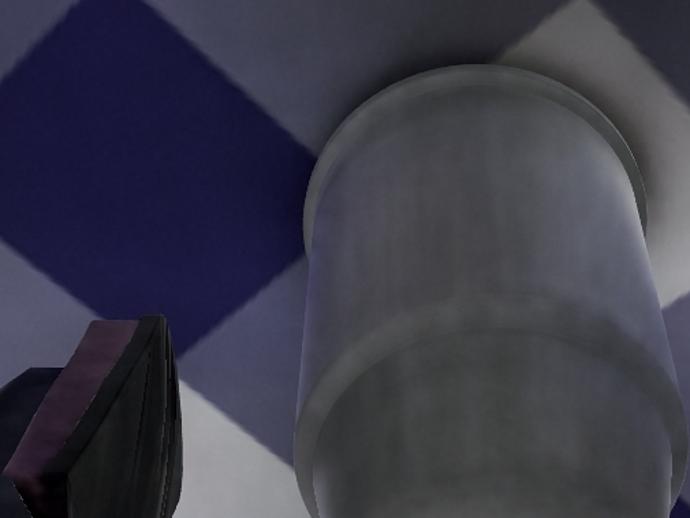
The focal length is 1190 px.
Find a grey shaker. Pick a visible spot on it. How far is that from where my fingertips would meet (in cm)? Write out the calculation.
Where the fingertips would meet: at (501, 369), depth ≈ 13.5 cm
Grey shaker: at (513, 495), depth ≈ 9.5 cm
Ahead = object depth - fingertip depth = 9.5 - 13.5 = -4.0 cm
Right of the fingertips ≈ -0.2 cm
Down from the fingertips ≈ 0.8 cm
Total distance = √(ahead² + right² + down²) = √((-4.0)² + (-0.2)² + 0.8²) = 4.1 cm
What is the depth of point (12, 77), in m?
0.151
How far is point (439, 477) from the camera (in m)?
0.096
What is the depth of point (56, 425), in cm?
9.8
